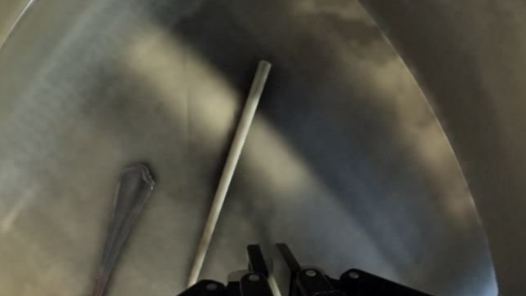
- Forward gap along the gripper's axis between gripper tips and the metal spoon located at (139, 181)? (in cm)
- 2.0 cm
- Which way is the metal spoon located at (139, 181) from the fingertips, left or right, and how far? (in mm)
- 76 mm left
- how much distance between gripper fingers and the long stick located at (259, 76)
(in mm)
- 105 mm
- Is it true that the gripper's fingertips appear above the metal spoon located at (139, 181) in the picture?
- no
